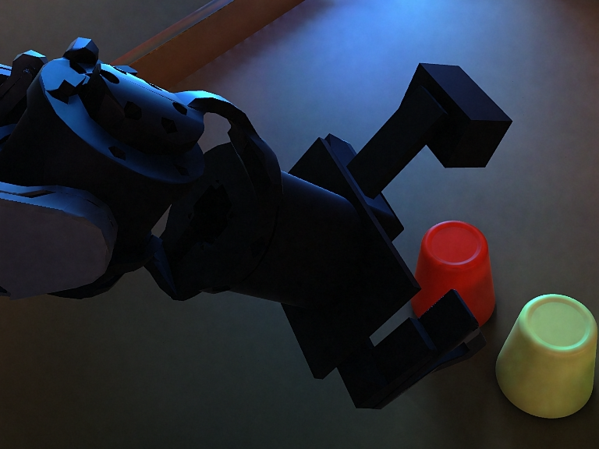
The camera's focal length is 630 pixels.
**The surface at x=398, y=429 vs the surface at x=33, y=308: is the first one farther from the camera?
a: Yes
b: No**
b

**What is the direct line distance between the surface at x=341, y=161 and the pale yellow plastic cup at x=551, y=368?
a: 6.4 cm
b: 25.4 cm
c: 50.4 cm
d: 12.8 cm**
b

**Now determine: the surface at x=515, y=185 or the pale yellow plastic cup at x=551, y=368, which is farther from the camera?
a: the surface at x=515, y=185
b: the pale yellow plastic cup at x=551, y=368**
a

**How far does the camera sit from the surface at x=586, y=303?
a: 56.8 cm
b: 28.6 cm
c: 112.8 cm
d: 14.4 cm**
a

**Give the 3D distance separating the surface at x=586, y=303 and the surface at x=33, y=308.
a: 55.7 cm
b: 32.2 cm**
a

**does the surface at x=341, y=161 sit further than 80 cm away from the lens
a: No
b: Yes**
a

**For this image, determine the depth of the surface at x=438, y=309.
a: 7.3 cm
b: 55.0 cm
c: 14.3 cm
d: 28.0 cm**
d

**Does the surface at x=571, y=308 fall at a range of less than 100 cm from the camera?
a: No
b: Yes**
b

